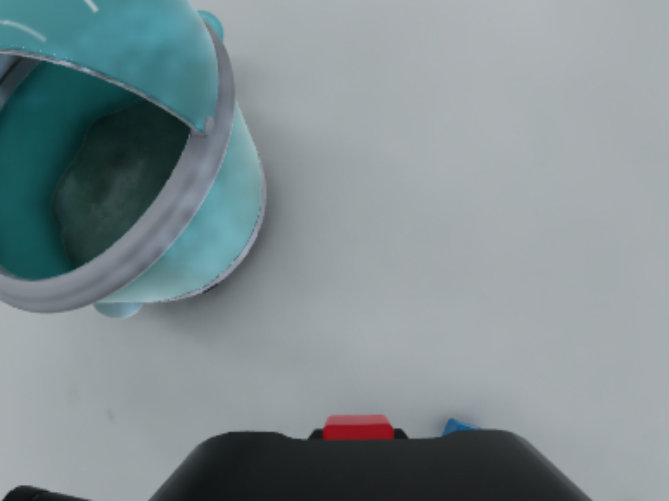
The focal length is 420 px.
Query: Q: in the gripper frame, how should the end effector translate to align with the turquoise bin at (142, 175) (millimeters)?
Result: Left: 115 mm, up: 92 mm.
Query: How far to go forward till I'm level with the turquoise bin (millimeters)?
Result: Around 98 mm.
